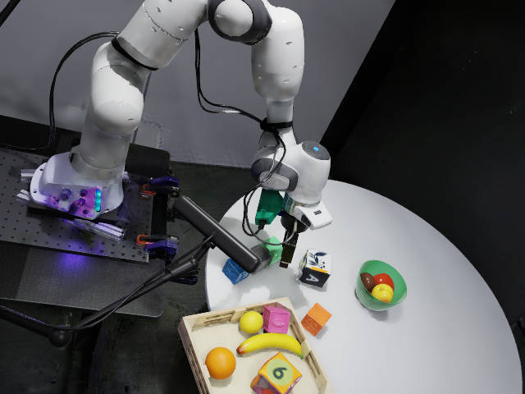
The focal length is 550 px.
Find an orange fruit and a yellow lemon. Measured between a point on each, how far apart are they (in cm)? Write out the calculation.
Orange fruit: pixel (215, 361), depth ≈ 123.1 cm
Yellow lemon: pixel (253, 326), depth ≈ 135.1 cm
Gap in the image plane ≈ 9.7 cm
Depth gap = 135.1 − 123.1 = 12.0 cm
Straight-line distance = √(gap in the image plane² + depth gap²) = √(9.7² + 12.0²) = 15.4 cm
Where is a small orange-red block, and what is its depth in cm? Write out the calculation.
Location: (313, 322)
Opposite edges: (306, 330), (324, 308)
Apparent span = √((324 − 306)² + (330 − 308)²) = 28 px
Real span ≈ 7.3 cm
Distance from the camera = focal length × real span ÷ apparent span = 550 × 7.3 ÷ 28 = 143.4 cm
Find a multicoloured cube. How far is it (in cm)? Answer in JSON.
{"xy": [270, 377], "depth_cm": 122.7}
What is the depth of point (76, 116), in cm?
249.3
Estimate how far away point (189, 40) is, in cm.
234.0
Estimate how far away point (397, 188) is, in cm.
256.4
